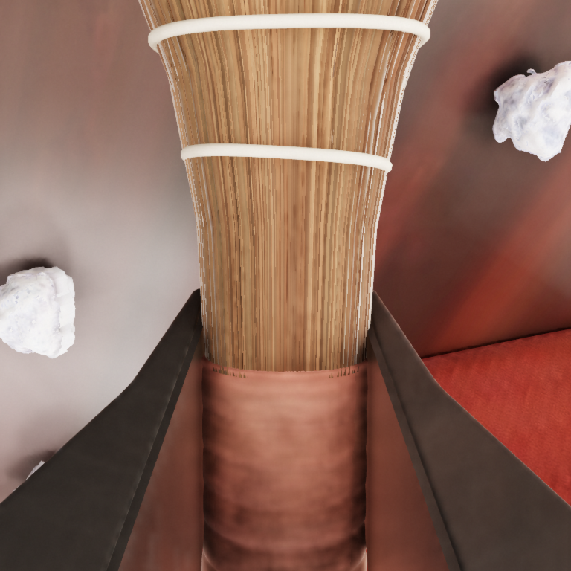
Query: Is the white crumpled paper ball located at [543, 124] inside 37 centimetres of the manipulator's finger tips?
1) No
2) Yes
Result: 2)
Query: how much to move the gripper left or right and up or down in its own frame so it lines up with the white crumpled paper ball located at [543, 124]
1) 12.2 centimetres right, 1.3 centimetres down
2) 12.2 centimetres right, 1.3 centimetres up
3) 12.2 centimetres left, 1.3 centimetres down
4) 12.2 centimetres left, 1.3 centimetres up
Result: 1)
